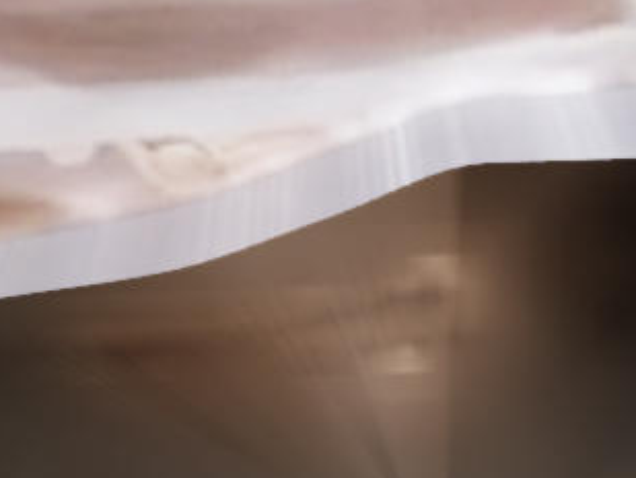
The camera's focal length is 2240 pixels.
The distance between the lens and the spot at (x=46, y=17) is 600 mm.
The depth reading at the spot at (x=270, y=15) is 603 mm.
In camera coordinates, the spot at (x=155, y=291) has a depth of 570 mm.
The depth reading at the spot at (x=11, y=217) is 615 mm.
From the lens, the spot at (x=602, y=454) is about 585 mm away.
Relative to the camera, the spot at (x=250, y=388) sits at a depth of 579 mm.
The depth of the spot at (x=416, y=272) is 569 mm.
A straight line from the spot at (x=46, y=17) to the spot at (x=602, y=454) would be 187 mm long.
